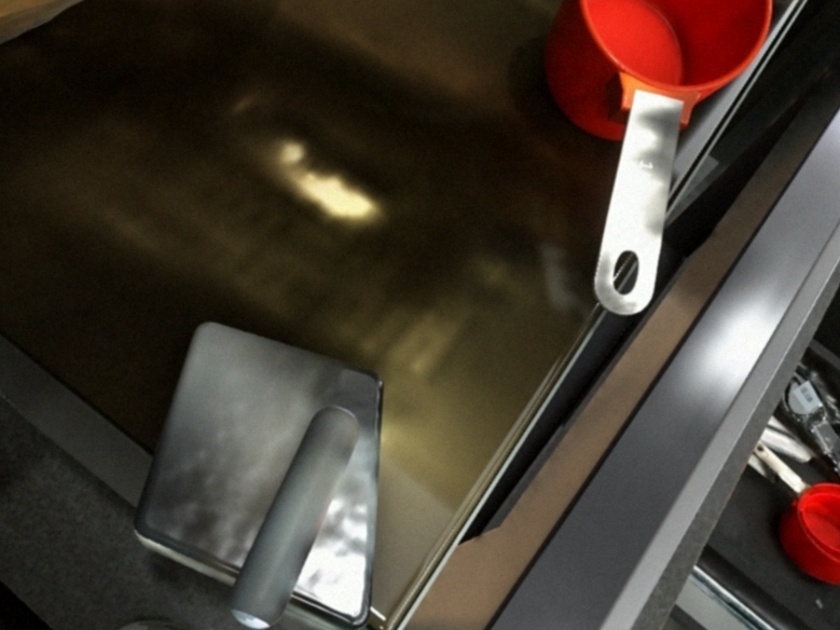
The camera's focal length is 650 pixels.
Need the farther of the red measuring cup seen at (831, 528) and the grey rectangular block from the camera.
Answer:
red measuring cup
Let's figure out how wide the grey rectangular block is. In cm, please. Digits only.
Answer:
4.9
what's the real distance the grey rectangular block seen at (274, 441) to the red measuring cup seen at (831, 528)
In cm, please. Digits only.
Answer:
72.8
